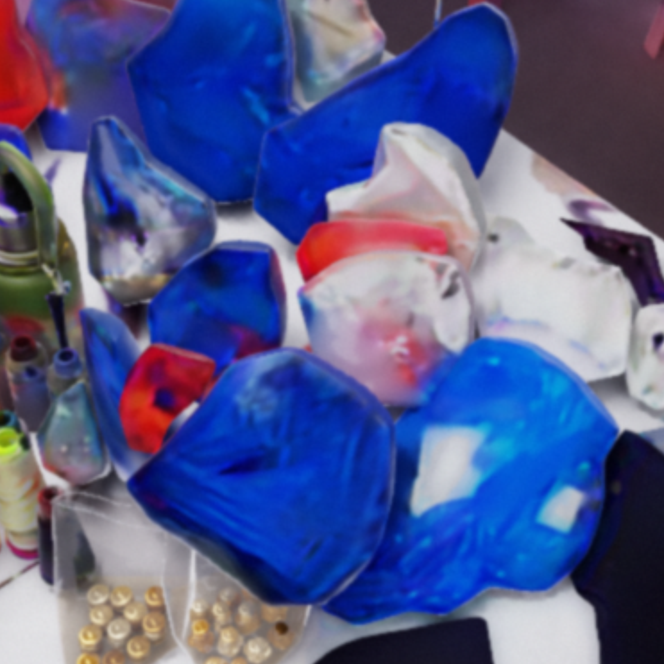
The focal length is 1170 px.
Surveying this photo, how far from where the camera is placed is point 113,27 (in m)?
1.504

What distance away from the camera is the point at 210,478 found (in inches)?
35.97

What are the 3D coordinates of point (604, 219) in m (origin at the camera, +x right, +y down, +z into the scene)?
(0.337, -0.139, 1.427)

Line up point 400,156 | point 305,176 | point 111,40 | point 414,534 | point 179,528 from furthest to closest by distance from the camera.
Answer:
point 111,40 → point 305,176 → point 400,156 → point 414,534 → point 179,528

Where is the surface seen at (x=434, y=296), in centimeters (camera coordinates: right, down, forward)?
(10.1, -3.6, 115.6)

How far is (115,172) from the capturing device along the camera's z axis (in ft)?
4.025

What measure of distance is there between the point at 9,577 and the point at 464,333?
47.7 centimetres

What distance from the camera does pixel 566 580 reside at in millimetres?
1079

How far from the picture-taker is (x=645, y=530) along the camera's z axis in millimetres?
1071

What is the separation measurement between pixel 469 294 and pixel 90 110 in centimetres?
58.7

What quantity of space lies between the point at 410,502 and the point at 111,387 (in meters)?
0.288

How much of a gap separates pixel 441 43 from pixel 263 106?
23.1cm

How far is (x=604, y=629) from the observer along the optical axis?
103.2cm

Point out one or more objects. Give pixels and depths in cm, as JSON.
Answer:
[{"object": "big blue bag", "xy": [256, 485], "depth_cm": 93.3}]

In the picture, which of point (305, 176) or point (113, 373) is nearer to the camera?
point (113, 373)

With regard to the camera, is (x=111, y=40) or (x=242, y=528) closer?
(x=242, y=528)

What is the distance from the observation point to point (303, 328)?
1.289 metres

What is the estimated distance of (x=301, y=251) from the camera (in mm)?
1205
